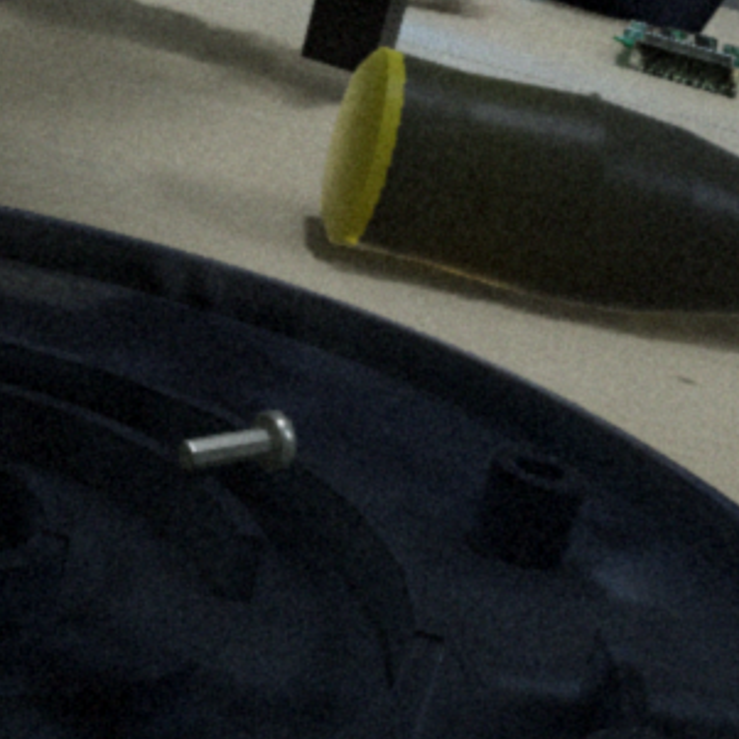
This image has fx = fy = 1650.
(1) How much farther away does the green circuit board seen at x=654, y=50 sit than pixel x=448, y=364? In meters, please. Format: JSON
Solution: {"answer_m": 0.504}
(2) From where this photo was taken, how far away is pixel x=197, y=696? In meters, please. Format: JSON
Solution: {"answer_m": 0.098}
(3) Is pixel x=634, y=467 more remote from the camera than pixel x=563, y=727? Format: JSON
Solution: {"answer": true}
